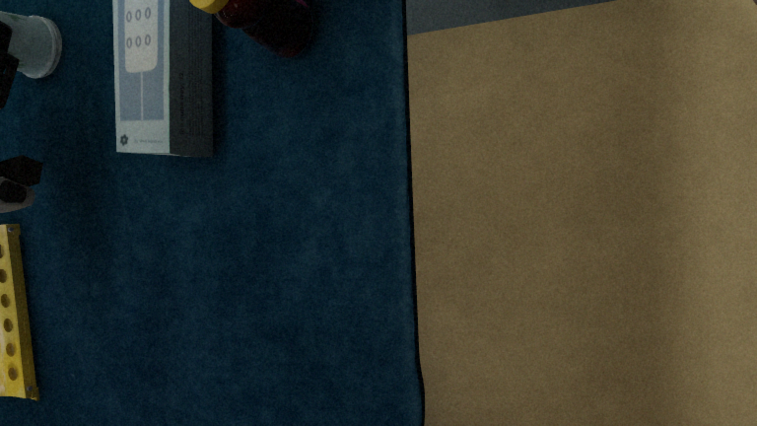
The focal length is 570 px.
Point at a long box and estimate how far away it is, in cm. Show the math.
Location: (168, 111)
Opposite edges: (114, 78), (211, 77)
Size in the image = √((211 − 114)² + (78 − 77)²) = 97 px
Real size ≈ 9.6 cm
Distance = focal length × real size ÷ size in the image = 570 × 9.6 ÷ 97 = 56.4 cm
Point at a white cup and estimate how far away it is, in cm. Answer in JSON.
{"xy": [42, 59], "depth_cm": 69.7}
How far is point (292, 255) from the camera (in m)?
0.59
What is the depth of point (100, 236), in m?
0.70
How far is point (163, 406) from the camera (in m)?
0.68
